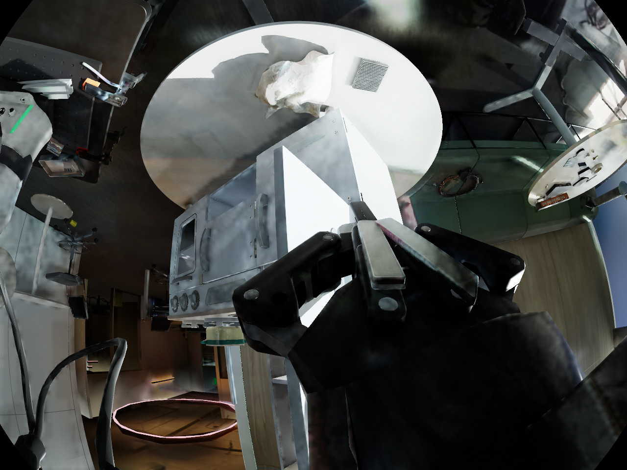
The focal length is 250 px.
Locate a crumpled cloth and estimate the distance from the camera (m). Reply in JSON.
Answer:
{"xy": [286, 91], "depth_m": 0.441}

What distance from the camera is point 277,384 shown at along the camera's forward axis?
45.3 centimetres

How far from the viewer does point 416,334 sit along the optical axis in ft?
0.216

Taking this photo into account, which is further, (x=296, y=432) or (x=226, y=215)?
(x=226, y=215)

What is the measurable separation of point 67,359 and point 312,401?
0.599 feet

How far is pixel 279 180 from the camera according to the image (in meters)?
0.184

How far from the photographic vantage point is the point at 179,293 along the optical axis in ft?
2.417

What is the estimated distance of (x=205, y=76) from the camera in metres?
0.436

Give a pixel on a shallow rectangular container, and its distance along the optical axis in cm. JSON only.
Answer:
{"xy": [59, 163], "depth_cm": 43.9}

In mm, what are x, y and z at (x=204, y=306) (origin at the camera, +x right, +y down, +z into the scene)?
(-294, 195, 623)

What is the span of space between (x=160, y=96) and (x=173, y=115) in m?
0.070

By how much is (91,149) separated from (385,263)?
743 millimetres

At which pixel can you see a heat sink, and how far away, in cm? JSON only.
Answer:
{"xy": [370, 74], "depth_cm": 47.1}

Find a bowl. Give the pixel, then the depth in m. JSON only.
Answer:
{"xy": [221, 338], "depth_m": 0.671}

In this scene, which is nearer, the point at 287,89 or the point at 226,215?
the point at 287,89

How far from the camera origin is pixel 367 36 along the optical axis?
38.9cm

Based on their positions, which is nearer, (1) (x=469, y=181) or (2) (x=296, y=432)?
(2) (x=296, y=432)

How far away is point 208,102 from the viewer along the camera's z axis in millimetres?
505

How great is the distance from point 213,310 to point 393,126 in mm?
696

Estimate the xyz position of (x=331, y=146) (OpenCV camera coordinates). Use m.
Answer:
(0.037, -0.177, 0.483)

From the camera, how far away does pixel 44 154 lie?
0.390 m
